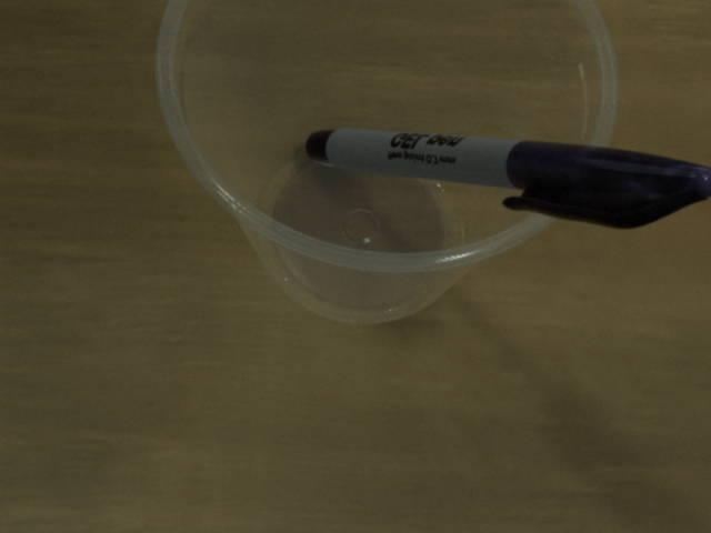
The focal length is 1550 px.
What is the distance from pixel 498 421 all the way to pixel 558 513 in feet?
0.087

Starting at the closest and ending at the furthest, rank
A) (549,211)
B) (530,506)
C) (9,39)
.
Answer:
(549,211) → (530,506) → (9,39)

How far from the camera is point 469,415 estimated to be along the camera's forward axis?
1.237ft

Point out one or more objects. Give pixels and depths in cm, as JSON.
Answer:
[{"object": "gel pen", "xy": [569, 194], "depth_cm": 30.6}]

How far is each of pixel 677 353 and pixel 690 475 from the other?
0.106ft

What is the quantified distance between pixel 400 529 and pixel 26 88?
154mm

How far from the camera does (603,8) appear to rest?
0.437 metres

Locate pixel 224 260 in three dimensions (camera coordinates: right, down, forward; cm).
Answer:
(-3.3, -0.2, 39.1)

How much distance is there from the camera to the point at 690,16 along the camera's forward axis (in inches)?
17.24

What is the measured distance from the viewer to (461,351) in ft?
1.262

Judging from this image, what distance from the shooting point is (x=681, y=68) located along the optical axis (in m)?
0.429

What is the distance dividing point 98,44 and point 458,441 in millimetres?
146

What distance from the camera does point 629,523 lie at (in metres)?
0.368

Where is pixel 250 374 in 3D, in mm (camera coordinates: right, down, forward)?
(-26, 26, 377)

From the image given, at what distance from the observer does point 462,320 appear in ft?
1.275

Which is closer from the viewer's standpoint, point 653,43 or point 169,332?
point 169,332

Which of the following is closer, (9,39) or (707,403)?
(707,403)

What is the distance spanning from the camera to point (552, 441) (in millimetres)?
376
